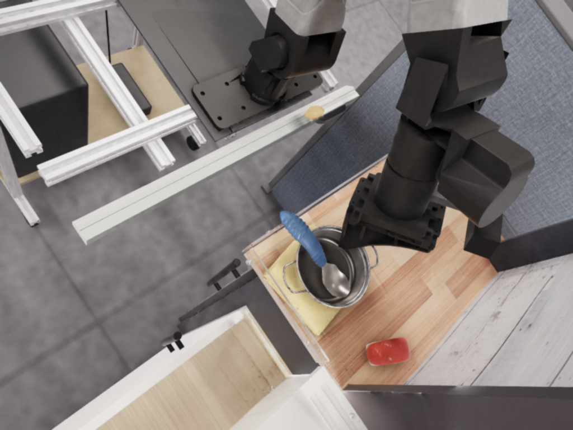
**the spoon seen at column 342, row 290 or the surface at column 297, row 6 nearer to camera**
the surface at column 297, row 6

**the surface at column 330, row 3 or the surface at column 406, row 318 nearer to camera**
the surface at column 330, row 3

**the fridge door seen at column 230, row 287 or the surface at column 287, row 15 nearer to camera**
the surface at column 287, row 15

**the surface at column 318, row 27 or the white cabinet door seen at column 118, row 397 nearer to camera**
the surface at column 318, row 27

